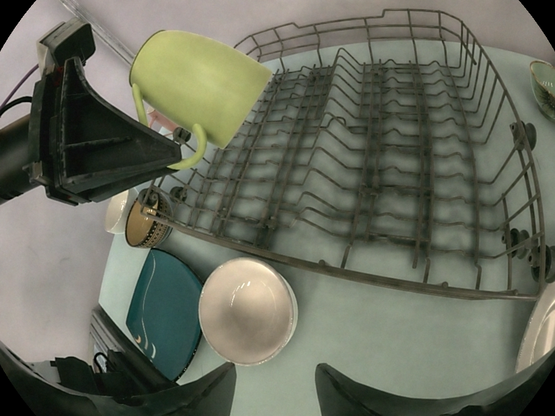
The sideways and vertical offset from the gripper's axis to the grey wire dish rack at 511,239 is 22.3 centimeters to the right and 4.1 centimeters up.
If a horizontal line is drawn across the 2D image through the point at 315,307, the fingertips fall below it.
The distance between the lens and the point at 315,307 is 21.7 centimeters.
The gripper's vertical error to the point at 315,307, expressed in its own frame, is 6.1 centimeters down.
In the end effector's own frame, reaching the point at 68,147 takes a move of 12.1 centimeters to the left, 11.4 centimeters up and 2.1 centimeters forward.
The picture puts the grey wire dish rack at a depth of 12.1 centimeters.
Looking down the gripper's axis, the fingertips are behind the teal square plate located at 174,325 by 14.6 centimeters.
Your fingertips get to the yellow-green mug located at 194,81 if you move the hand 5.5 centimeters to the left, 15.0 centimeters up and 7.5 centimeters forward.
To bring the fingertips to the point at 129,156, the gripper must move 9.5 centimeters to the left, 10.2 centimeters up and 5.4 centimeters forward.
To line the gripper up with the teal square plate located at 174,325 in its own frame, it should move 15.5 centimeters to the left and 14.7 centimeters down.
